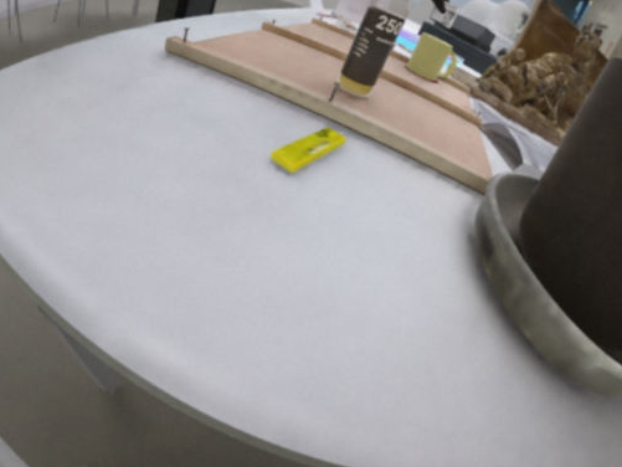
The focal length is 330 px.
Which one is closer up, the grey pot located at <620, 241> or the yellow green cup located at <430, 46>?
grey pot

From where the camera stands, is the surface at <586, 56> or the light wooden board located at <292, 71> closer?
light wooden board located at <292, 71>

Who is nearer to the camera, the clear bottle located at <368, 49> or the yellow rectangular block located at <299, 150>?
yellow rectangular block

ok so the surface at <440, 129> and the surface at <487, 19>, which one is further away from the camera in this shot
surface at <487, 19>

camera to the surface at <558, 314> longer than camera to the surface at <545, 111>? (Y/N)
N

I'd like the distance from the camera to the surface at <412, 70>. I need it in cm. Just the number.
66.2

